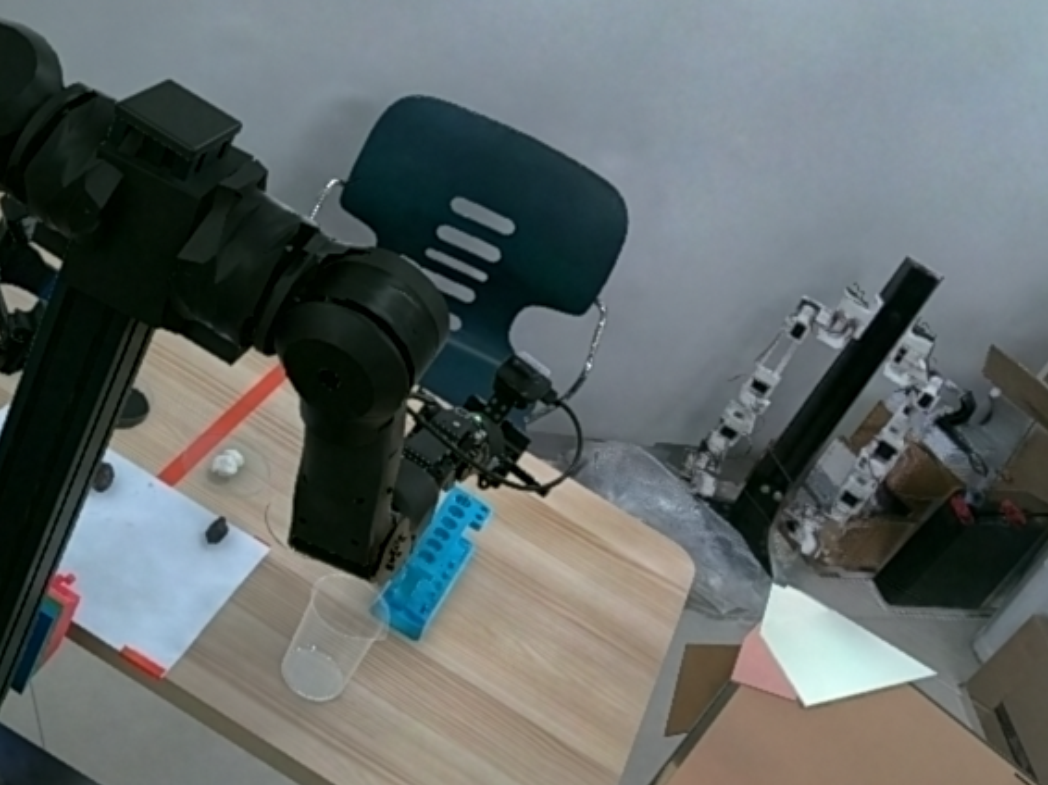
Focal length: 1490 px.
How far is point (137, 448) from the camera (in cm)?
152.2
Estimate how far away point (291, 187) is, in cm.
253.3
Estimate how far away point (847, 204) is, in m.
3.02
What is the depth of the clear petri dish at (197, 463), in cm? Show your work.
Real size ≈ 9.6 cm
Edges: (183, 451), (269, 480)
Apparent size = √((269 − 183)² + (480 − 451)²) = 91 px
Depth = focal length × real size ÷ apparent size = 1490 × 9.6 ÷ 91 = 157.2 cm
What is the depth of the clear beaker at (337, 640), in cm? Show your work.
Real size ≈ 6.5 cm
Edges: (300, 625), (366, 652)
Apparent size = √((366 − 300)² + (652 − 625)²) = 71 px
Depth = focal length × real size ÷ apparent size = 1490 × 6.5 ÷ 71 = 136.4 cm
